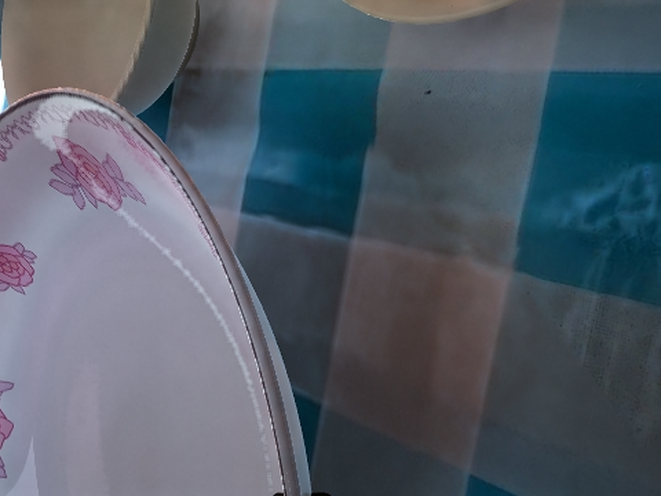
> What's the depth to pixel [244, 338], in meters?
0.139 meters, roughly.
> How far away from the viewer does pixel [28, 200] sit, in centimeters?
18.2 centimeters, roughly.
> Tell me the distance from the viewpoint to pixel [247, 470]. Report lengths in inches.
5.6 inches, roughly.
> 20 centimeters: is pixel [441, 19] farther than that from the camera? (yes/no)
no
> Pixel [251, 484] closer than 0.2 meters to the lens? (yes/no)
yes
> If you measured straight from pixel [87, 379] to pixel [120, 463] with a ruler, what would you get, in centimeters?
Estimated: 2.8 centimeters.
